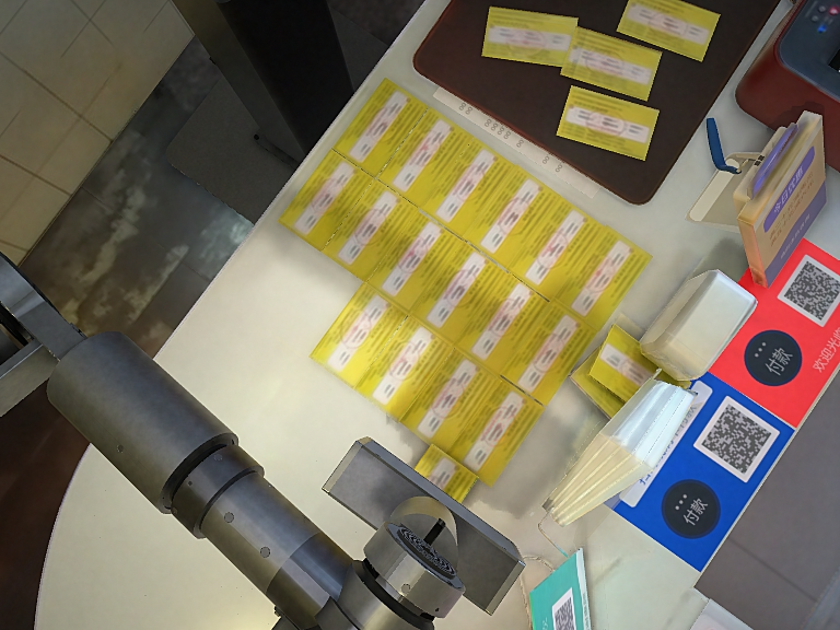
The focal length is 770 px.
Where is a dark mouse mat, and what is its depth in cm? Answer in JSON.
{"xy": [478, 77], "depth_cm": 77.4}
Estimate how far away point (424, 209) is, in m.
0.761
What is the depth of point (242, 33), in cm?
100.9
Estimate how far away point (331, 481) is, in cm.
55.7
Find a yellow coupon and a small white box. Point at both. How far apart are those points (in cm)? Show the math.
Yellow coupon: at (431, 251), depth ≈ 75.4 cm
Small white box: at (701, 324), depth ≈ 64.9 cm
Offset across the image ≈ 23.8 cm
Depth offset = 75.4 - 64.9 = 10.5 cm
Straight-line distance = sqrt(offset across the image^2 + depth offset^2) = sqrt(23.8^2 + 10.5^2) = 26.0 cm
